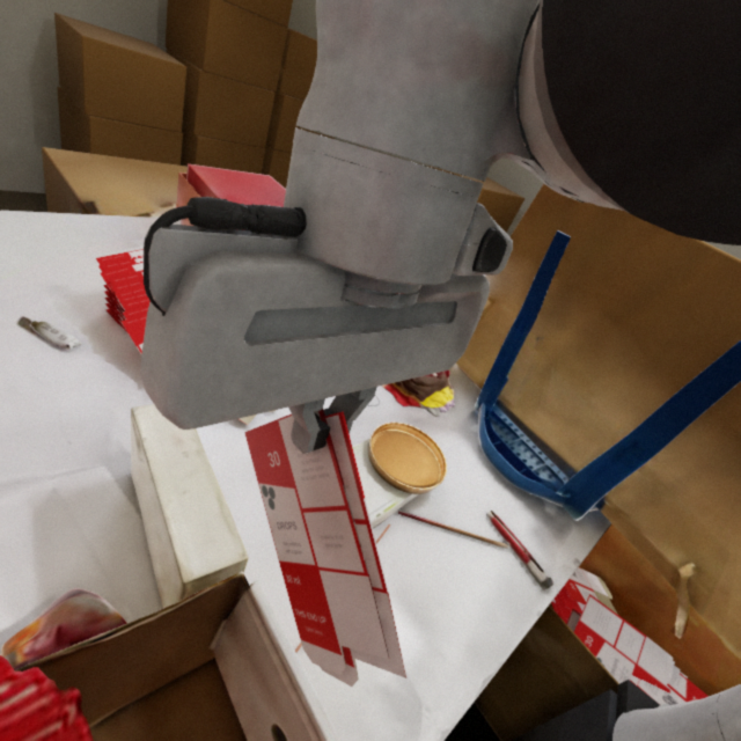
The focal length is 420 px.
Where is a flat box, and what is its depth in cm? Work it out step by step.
Position in the image: (331, 614)
Endpoints: (282, 417), (345, 647)
Size in the image = sqrt((345 - 282)^2 + (647 - 417)^2) = 238 px
True size ≈ 15.6 cm
Distance from the camera = focal length * true size / size in the image = 420 * 15.6 / 238 = 27.5 cm
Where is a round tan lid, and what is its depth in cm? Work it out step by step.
Position in the image: (417, 450)
Endpoints: (376, 427), (435, 487)
Size in the image = sqrt((435 - 376)^2 + (487 - 427)^2) = 84 px
True size ≈ 14.5 cm
Distance from the camera = focal length * true size / size in the image = 420 * 14.5 / 84 = 72.5 cm
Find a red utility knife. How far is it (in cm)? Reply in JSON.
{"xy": [519, 545], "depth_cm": 70.3}
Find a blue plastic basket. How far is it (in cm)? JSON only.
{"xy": [518, 466], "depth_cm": 86.4}
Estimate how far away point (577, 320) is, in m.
0.816
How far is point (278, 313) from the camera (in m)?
0.178
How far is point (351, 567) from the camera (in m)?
0.259
